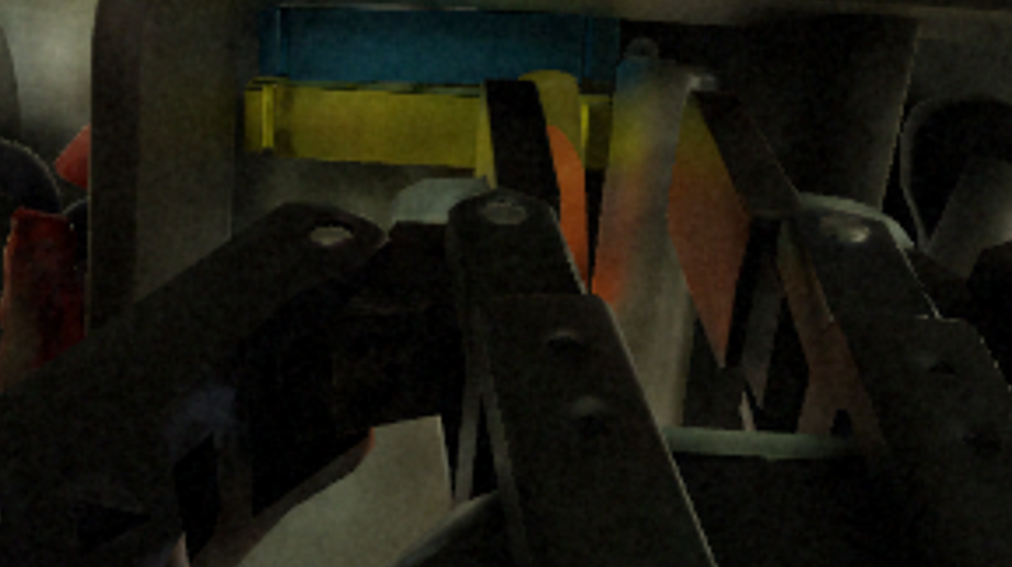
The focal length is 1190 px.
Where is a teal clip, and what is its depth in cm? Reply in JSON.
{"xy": [302, 33], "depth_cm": 20.2}
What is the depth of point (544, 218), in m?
0.12
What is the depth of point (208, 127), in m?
0.20
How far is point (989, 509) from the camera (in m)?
0.08
